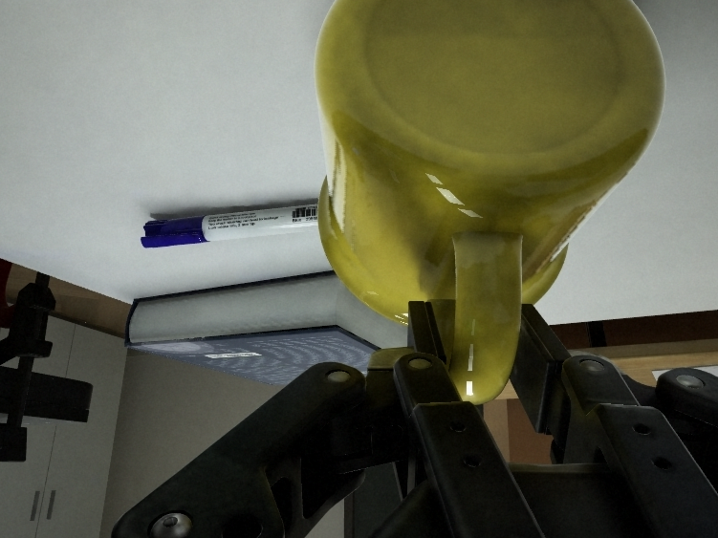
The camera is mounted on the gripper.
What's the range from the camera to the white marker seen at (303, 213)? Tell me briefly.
Around 30.1 cm.
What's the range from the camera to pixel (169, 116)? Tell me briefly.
Around 23.5 cm.
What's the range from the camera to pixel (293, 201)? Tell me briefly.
Around 30.8 cm.
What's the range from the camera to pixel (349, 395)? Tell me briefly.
Around 11.1 cm.
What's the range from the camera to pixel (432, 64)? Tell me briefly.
Around 13.3 cm.
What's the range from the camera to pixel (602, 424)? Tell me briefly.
Around 9.5 cm.
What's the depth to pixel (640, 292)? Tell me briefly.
About 45.9 cm from the camera.
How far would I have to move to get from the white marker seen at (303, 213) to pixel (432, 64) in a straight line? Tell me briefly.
Looks like 17.6 cm.
